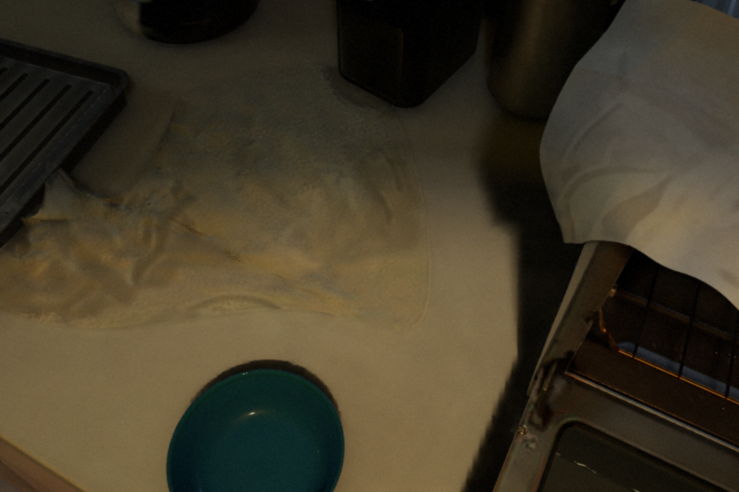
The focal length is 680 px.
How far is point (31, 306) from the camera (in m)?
0.55
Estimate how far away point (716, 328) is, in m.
0.48
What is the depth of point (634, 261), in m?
0.53
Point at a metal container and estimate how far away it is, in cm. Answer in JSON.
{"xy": [558, 4], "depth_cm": 62.0}
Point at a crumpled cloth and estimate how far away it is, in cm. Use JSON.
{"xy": [265, 188], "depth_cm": 64.3}
